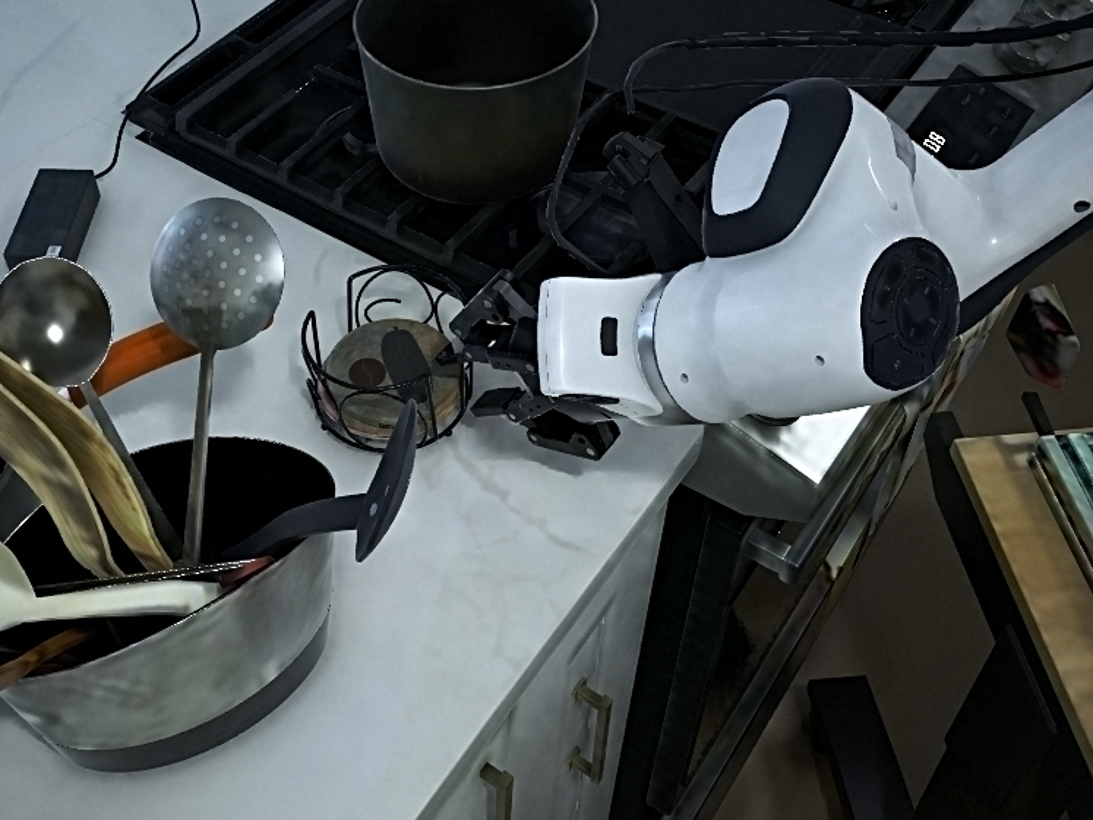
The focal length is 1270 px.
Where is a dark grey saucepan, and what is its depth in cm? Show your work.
Location: (498, 95)
Opposite edges: (357, 3), (580, 106)
Size in pixels = sqrt((580 - 357)^2 + (106 - 3)^2) = 246 px
True size: about 19.8 cm
Distance = focal length * true size / size in pixels = 1270 * 19.8 / 246 = 102.2 cm
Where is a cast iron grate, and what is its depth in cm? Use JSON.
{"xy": [471, 270], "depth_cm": 100.7}
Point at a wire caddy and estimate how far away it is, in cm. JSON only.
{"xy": [464, 385], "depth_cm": 90.7}
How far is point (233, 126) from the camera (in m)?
1.193
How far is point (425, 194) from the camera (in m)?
1.037
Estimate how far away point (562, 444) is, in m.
0.830
